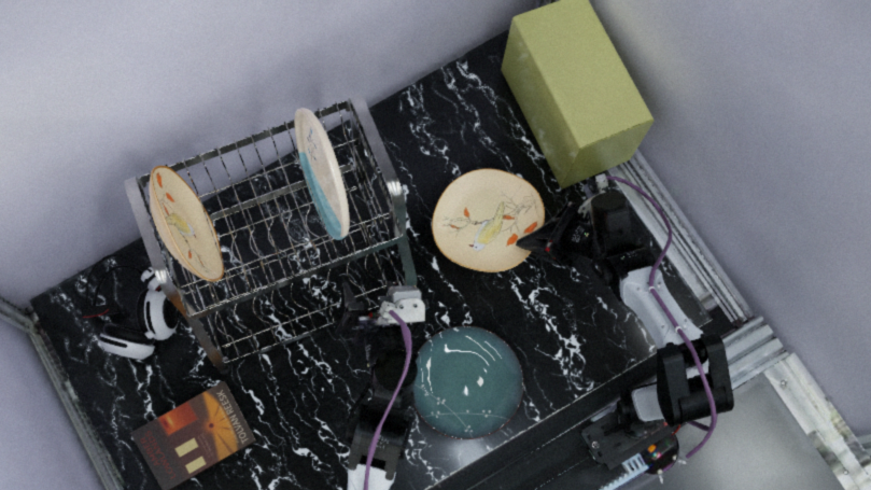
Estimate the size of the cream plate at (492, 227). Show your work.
True size ≈ 19.7 cm
Edge pixels: (466, 267), (508, 172)
Apparent size = sqrt((508 - 466)^2 + (267 - 172)^2) = 104 px
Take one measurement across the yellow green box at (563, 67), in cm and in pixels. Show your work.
True size ≈ 33.6 cm
Edge pixels: (533, 9), (614, 166)
Apparent size = sqrt((614 - 533)^2 + (166 - 9)^2) = 177 px
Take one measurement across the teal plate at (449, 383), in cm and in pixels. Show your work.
True size ≈ 21.2 cm
Edge pixels: (468, 325), (468, 439)
Apparent size = 439 - 325 = 114 px
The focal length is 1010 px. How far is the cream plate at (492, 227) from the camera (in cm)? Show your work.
Distance = focal length * true size / apparent size = 1010 * 19.7 / 104 = 191.3 cm
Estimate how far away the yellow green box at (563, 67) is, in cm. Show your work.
Distance = focal length * true size / apparent size = 1010 * 33.6 / 177 = 191.7 cm
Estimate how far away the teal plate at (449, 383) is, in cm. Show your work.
Distance = focal length * true size / apparent size = 1010 * 21.2 / 114 = 187.8 cm
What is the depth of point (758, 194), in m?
1.722
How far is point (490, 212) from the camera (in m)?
1.859
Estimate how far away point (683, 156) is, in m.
1.904
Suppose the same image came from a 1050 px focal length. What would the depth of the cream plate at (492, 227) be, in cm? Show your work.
Distance = focal length * true size / apparent size = 1050 * 19.7 / 104 = 198.9 cm
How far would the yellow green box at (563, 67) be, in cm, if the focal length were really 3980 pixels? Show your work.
Distance = focal length * true size / apparent size = 3980 * 33.6 / 177 = 755.5 cm
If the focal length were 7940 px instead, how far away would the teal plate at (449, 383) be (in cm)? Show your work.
Distance = focal length * true size / apparent size = 7940 * 21.2 / 114 = 1476.6 cm
